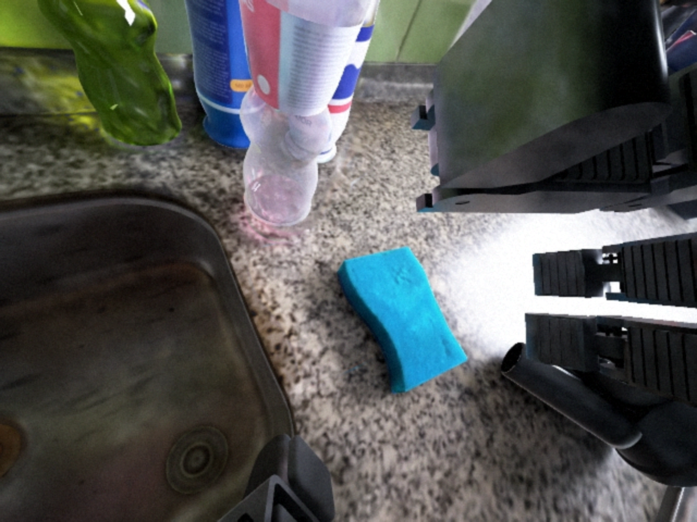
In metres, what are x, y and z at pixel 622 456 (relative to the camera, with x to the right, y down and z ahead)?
(0.233, 0.166, 0.227)

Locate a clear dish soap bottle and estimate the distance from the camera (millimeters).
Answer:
(285, 111), 160 millimeters

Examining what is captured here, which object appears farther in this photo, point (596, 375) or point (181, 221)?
point (181, 221)

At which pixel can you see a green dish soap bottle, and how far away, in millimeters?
(120, 26), 174 millimeters

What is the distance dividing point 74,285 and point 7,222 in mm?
102

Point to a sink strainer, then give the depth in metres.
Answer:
(205,451), 0.264 metres

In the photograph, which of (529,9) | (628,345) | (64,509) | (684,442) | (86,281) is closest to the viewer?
(529,9)

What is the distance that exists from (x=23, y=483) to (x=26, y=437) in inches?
1.45

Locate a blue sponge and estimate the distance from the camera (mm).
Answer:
(401, 320), 218 mm

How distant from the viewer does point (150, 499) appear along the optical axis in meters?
0.25

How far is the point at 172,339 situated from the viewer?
31.2cm

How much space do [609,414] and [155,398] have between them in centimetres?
41.3

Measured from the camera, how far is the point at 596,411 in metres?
0.21

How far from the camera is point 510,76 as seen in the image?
3.6 cm

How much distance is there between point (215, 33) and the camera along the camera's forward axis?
19.5 cm

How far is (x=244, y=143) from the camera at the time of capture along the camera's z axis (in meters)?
0.28

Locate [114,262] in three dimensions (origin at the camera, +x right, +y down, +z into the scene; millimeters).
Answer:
(-275, 2, 314)

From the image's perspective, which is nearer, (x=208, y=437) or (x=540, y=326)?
(x=540, y=326)

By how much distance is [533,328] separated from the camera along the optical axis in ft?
0.42

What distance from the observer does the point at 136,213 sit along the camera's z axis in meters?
0.28

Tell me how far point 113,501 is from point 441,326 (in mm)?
332
